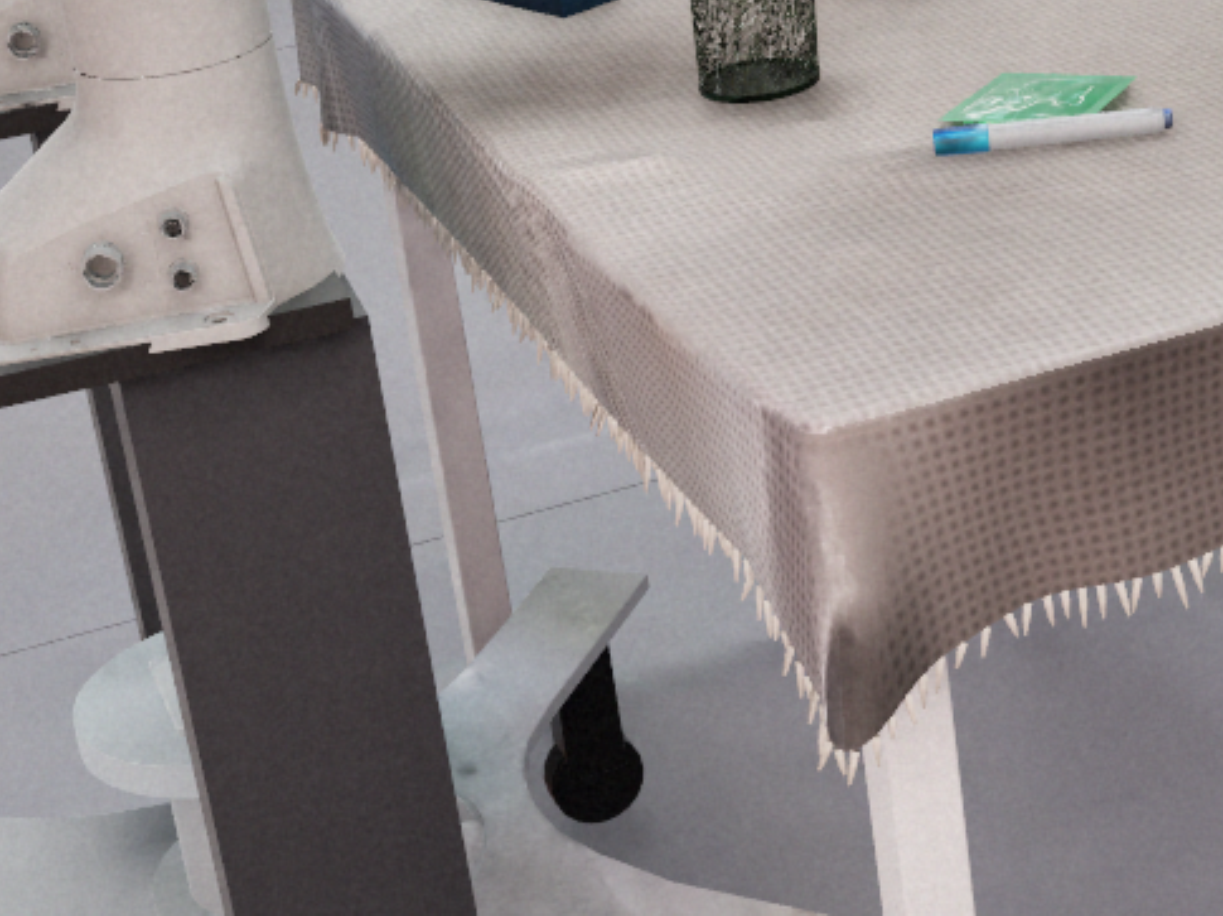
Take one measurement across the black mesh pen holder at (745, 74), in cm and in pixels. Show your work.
Physical size ~ 7.7 cm
Edges: (693, 17), (813, 12)
Size in pixels = sqrt((813 - 693)**2 + (17 - 12)**2) = 120 px
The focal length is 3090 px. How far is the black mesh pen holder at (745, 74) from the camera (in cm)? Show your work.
Depth = focal length * physical size / size in pixels = 3090 * 7.7 / 120 = 198.3 cm
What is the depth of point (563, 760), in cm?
254.0
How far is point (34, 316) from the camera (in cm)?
167.3
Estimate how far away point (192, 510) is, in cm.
171.7
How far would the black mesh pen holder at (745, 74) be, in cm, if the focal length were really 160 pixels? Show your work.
Depth = focal length * physical size / size in pixels = 160 * 7.7 / 120 = 10.3 cm
